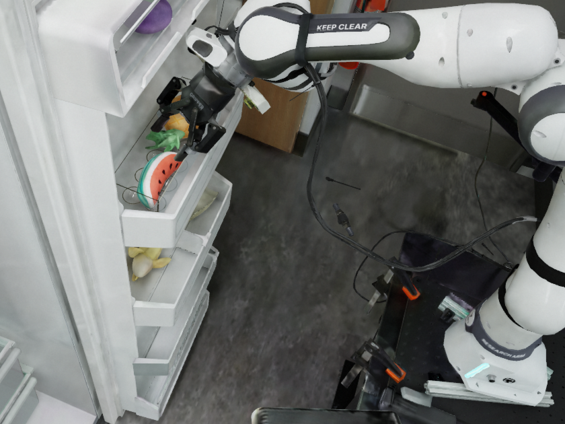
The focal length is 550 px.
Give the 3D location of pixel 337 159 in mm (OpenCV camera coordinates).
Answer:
(286, -277, 2889)

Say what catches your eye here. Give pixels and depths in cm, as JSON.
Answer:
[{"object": "banana plush toy", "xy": [142, 266], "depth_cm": 127.4}, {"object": "dark grey elongated block", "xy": [415, 404], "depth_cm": 112.9}]

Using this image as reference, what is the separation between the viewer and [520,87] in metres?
0.74

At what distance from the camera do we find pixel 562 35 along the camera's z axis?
761 mm

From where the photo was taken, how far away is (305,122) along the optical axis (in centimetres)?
267.8

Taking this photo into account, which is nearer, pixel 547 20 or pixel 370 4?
pixel 547 20

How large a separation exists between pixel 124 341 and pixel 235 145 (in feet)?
5.35

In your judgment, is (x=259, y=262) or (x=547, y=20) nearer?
(x=547, y=20)

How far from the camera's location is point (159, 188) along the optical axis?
3.344 ft

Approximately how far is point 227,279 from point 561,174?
170.1 cm

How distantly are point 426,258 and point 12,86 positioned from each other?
103.8 cm

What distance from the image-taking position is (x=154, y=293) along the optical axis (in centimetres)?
129.9

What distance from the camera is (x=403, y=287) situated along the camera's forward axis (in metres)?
1.30

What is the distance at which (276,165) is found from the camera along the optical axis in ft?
9.14

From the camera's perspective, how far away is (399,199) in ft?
9.18

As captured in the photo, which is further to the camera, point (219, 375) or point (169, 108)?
point (219, 375)

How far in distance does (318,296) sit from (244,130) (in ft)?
3.07

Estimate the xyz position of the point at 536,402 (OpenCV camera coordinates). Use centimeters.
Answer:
(51.6, 38.8, 114.1)
